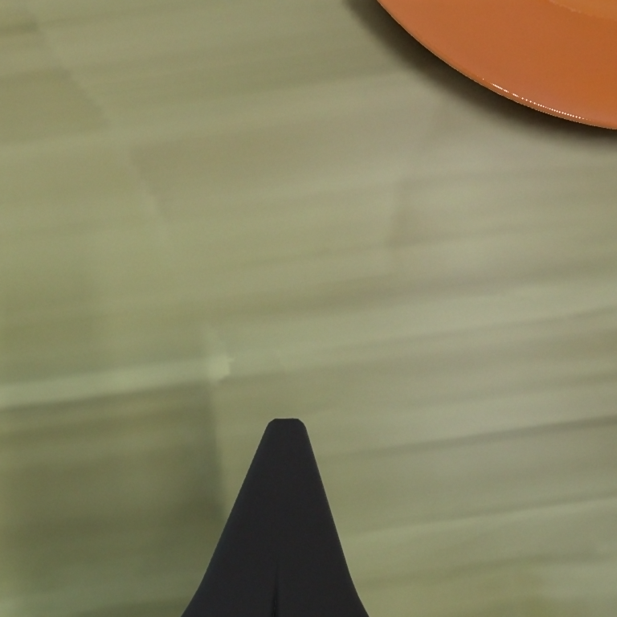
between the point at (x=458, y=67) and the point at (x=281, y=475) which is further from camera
The point at (x=458, y=67)

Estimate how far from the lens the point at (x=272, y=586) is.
About 6.6 centimeters

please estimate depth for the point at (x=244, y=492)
About 8.0 centimeters

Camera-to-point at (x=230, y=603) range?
About 6.4 centimeters

